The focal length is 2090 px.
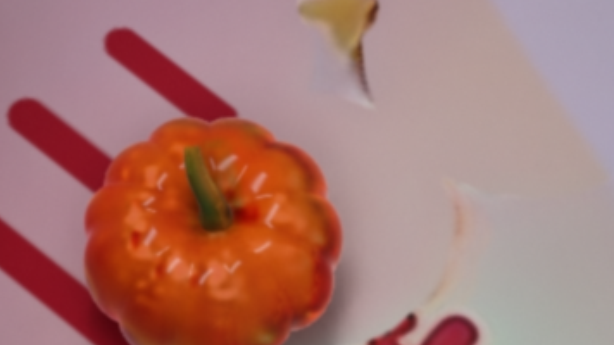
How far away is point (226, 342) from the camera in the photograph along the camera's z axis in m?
0.682

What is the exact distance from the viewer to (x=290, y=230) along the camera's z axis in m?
0.686

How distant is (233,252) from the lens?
679 millimetres

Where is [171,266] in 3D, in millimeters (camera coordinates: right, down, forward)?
(-44, 30, 676)

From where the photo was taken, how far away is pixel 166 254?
26.67 inches

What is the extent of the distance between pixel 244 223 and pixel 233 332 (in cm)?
3.6

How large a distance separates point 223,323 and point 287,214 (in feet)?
0.137

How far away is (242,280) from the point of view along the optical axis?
2.218 ft

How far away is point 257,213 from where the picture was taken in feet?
2.254

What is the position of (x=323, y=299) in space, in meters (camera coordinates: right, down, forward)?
(0.005, 0.042, 0.694)

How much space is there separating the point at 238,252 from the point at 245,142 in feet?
0.133

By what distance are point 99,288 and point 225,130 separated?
6.8 cm

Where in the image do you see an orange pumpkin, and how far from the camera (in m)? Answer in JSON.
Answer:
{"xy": [256, 268], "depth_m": 0.678}

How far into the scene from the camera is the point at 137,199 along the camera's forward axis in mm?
685

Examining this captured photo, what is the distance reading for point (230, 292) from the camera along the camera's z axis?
0.676 metres
